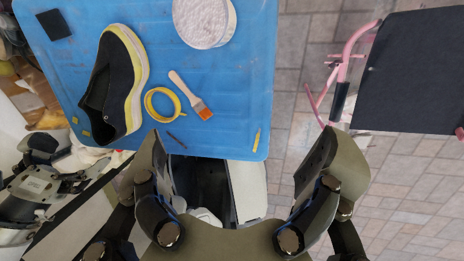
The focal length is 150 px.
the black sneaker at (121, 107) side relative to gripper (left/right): left
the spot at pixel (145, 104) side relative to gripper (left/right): left
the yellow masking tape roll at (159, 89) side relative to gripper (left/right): left
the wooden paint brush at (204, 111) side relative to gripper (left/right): left
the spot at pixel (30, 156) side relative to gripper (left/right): left
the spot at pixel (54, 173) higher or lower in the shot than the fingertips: lower
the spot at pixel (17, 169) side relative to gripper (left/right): left
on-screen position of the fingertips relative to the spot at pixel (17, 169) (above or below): above
